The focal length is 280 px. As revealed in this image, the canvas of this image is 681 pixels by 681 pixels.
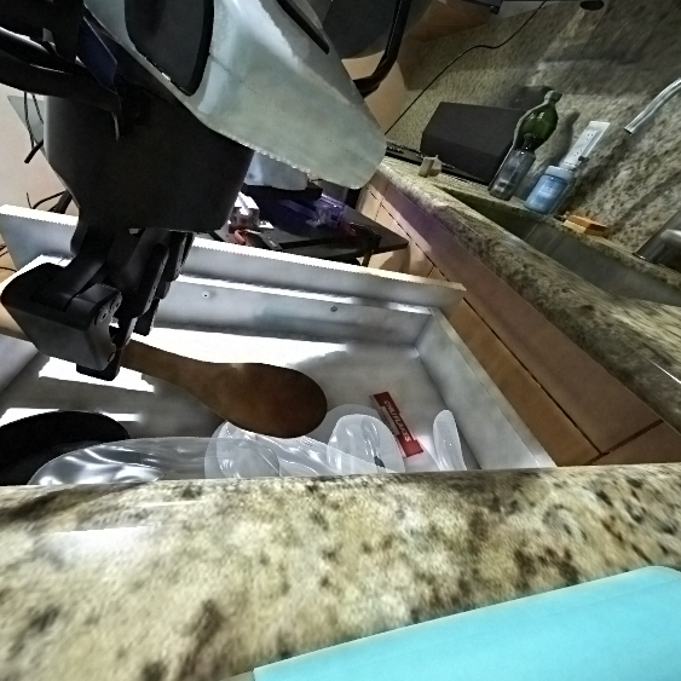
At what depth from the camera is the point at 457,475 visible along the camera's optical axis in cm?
11.2

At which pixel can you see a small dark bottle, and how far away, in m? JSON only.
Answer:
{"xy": [525, 153], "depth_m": 0.781}

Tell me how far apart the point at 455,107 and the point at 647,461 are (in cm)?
173.9

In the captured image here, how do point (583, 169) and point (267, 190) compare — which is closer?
point (267, 190)

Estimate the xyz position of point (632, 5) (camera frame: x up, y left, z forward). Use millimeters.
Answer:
(957, -823, 769)

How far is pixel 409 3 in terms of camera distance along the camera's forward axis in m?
0.10

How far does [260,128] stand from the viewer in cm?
5.8

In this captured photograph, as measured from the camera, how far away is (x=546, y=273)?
35.0 cm

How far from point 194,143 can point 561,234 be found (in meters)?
1.00

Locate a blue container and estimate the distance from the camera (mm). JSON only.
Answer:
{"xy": [549, 189], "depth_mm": 810}

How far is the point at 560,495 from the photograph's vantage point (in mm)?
115

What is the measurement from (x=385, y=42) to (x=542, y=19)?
1.53m

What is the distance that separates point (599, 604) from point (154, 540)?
0.337 ft

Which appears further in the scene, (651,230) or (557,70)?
(557,70)

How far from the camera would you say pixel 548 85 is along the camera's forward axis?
988mm

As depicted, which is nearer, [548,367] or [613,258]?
[548,367]

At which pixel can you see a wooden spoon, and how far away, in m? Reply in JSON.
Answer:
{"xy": [248, 403], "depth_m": 0.230}

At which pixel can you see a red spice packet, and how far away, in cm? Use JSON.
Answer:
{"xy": [408, 442], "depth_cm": 26.1}

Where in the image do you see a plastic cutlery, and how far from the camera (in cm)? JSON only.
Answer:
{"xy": [446, 427], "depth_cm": 28.1}

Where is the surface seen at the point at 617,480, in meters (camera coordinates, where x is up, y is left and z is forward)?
(-0.058, -0.117, 0.130)

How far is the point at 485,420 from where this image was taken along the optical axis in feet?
0.87

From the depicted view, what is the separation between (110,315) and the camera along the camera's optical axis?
117 mm
